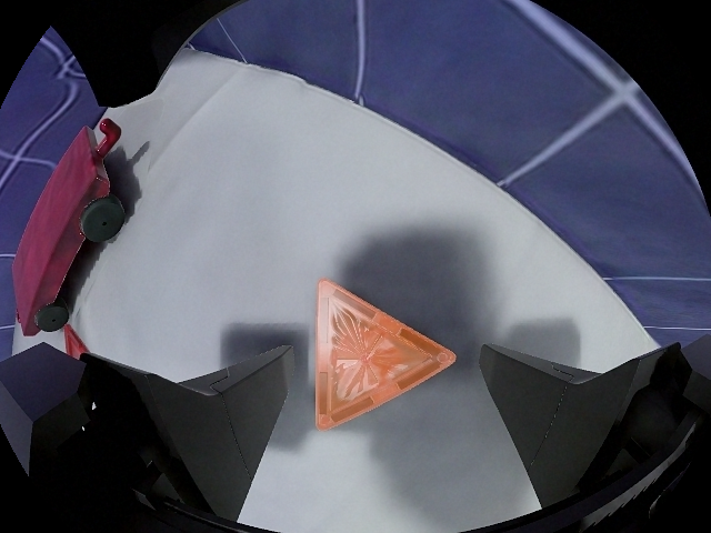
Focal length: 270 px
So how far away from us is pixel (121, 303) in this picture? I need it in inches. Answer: 4.9 in
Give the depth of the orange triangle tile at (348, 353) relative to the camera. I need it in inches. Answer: 4.4 in
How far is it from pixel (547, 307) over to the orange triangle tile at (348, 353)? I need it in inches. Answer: 4.2 in
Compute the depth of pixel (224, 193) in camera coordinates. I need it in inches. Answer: 5.2 in
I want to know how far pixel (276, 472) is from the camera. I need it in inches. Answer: 4.3 in
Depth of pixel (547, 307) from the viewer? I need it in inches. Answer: 4.6 in
